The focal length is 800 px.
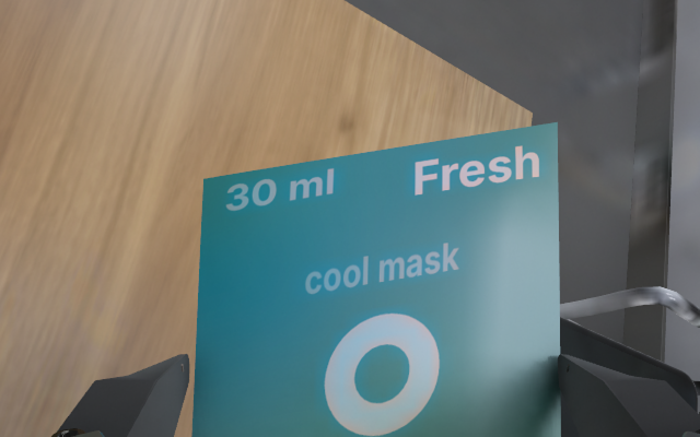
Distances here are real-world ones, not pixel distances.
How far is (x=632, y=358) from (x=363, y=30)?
878mm

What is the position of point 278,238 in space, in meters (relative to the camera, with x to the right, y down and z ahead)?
(-0.018, 0.005, 0.195)

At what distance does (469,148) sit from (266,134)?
14.29 inches

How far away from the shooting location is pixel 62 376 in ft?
1.448

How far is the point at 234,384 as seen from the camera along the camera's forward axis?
18.7 centimetres

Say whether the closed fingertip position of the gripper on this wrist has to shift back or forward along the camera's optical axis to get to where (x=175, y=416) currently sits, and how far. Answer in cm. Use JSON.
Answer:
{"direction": "back", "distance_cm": 2.4}

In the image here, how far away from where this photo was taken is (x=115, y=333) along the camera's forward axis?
0.463m

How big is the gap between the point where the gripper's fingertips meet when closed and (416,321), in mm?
15

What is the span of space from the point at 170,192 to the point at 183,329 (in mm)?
87

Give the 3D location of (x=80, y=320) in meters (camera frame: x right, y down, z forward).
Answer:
(-0.154, 0.058, 0.454)

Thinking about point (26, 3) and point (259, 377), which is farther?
point (26, 3)

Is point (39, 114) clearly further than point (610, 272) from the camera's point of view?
No

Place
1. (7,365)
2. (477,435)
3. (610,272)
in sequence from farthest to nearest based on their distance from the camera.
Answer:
(610,272) → (7,365) → (477,435)

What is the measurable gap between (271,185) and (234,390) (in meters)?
0.051

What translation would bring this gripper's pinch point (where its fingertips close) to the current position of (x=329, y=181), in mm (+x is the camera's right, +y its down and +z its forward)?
(-11, -43, 3)

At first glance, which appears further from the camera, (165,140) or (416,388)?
(165,140)

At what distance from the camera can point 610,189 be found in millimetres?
1984

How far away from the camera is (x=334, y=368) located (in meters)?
0.186

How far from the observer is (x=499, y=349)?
7.41 inches

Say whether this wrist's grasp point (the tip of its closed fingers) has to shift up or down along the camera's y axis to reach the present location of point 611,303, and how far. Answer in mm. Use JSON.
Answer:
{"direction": "down", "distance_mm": 91}

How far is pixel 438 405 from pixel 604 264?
1815 mm

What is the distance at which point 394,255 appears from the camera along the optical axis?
7.62 inches

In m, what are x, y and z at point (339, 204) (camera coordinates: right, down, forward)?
(-0.003, -0.003, 0.197)

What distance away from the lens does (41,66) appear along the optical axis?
0.478 m

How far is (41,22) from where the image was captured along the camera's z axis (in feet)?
1.591

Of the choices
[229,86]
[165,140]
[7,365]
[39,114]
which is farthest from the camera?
[229,86]
